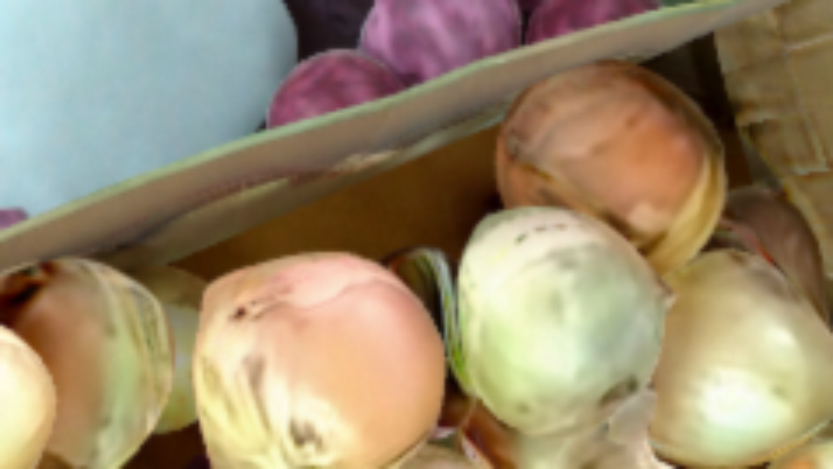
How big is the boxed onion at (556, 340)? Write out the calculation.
Real size: about 8.6 cm
Opposite edges: (540, 437), (579, 213)
Apparent size = sqrt((579 - 540)^2 + (437 - 213)^2) = 227 px
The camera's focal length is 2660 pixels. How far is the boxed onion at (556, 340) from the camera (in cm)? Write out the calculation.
Depth = focal length * real size / apparent size = 2660 * 8.6 / 227 = 100.8 cm
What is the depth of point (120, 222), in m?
1.009
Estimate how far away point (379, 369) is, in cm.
96.8
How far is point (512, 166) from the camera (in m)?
1.064
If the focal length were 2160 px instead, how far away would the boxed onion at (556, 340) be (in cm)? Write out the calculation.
Depth = focal length * real size / apparent size = 2160 * 8.6 / 227 = 81.8 cm
